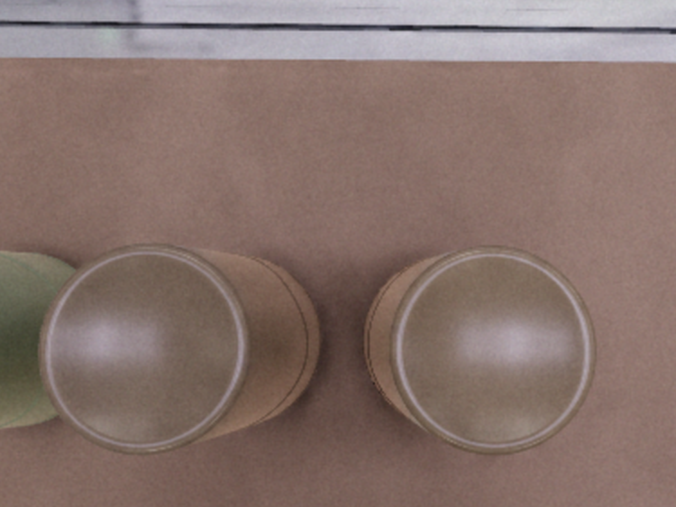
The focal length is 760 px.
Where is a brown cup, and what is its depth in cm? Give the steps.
Pixel: (511, 387)
Opposite edges: (456, 251), (506, 454)
Apparent size = √((506 - 456)² + (454 - 251)²) = 209 px
Actual size ≈ 6.6 cm
Depth = focal length · actual size / apparent size = 760 · 6.6 / 209 = 24.0 cm
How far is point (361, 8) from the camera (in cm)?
56.5
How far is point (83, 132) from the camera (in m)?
0.41
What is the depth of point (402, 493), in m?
0.39
